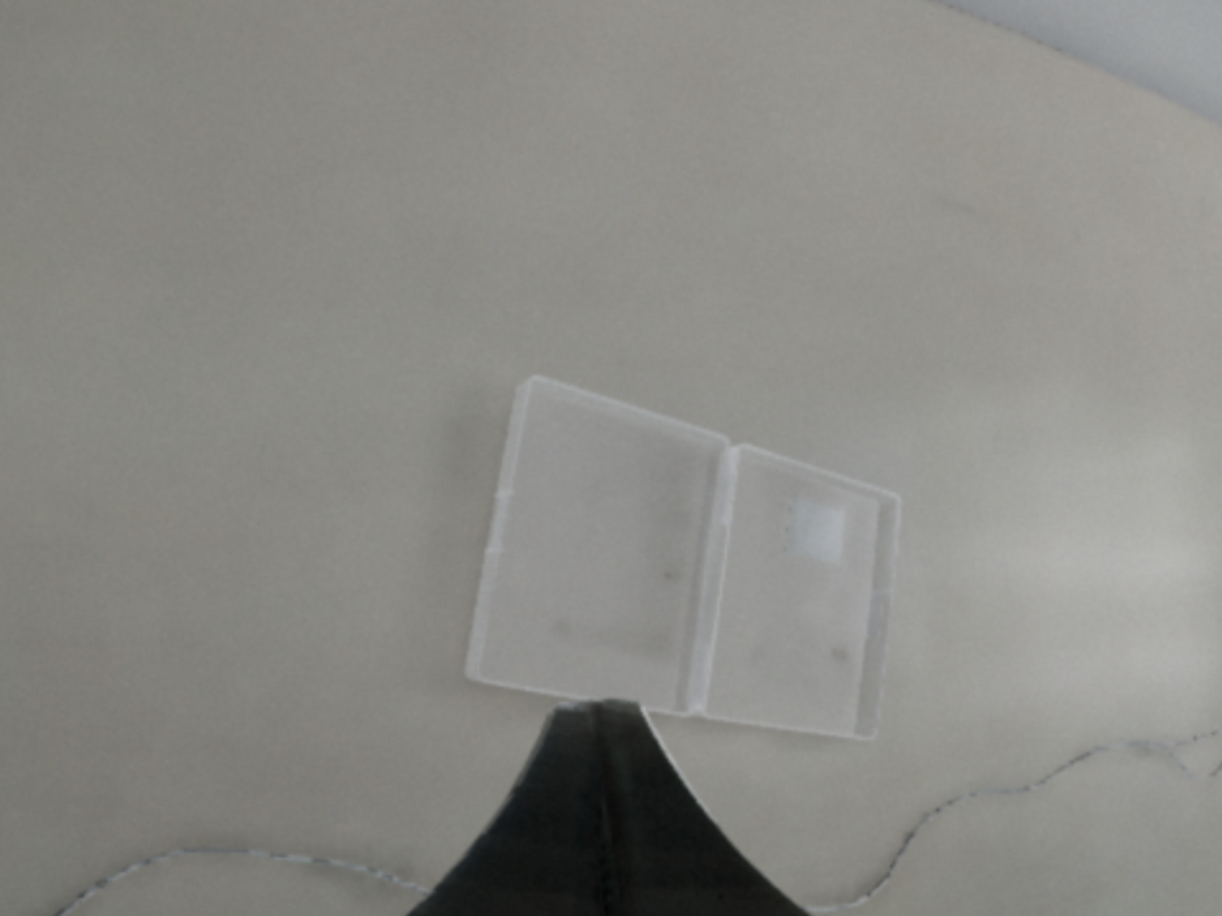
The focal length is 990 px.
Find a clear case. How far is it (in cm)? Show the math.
Position in the image: (804, 560)
Edge pixels: (668, 714), (718, 433)
Apparent size = sqrt((718 - 668)^2 + (714 - 433)^2) = 285 px
Real size ≈ 11.1 cm
Distance = focal length * real size / apparent size = 990 * 11.1 / 285 = 38.6 cm
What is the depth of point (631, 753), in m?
0.098
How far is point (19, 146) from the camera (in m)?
0.280
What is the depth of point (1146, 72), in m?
0.620
